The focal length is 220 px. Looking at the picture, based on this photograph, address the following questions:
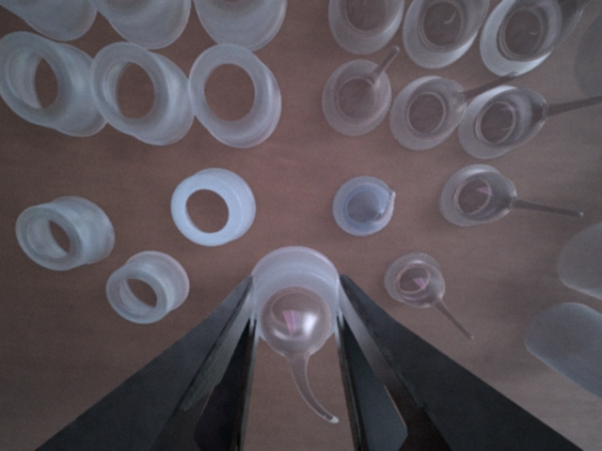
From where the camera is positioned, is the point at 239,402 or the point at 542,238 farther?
the point at 542,238

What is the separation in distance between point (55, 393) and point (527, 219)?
363 mm

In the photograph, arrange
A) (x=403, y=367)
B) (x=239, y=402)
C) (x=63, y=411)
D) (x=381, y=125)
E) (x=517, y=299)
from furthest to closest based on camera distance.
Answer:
(x=63, y=411) > (x=517, y=299) > (x=381, y=125) > (x=239, y=402) > (x=403, y=367)

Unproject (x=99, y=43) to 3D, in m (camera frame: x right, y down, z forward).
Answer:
(-0.104, -0.094, 0.107)

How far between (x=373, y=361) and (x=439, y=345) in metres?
0.14

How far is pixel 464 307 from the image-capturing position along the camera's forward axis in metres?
0.15

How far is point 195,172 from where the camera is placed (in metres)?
0.12

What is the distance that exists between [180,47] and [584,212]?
0.24 m

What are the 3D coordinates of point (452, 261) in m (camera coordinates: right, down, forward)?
(0.093, 0.022, 0.138)

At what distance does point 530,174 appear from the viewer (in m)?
0.12

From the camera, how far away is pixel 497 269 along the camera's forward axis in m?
0.14

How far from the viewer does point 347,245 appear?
0.14 m

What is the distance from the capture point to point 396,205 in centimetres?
12.9

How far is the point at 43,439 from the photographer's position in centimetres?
18.4

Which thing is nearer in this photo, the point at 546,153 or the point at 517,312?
the point at 546,153

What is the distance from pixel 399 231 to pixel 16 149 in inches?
9.12

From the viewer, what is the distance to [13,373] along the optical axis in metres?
0.16

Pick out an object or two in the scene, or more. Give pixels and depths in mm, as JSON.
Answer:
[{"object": "white collar ring", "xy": [7, 54], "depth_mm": 92}, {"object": "translucent cap", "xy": [586, 342], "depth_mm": 125}, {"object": "clear teat", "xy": [490, 136], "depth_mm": 107}]
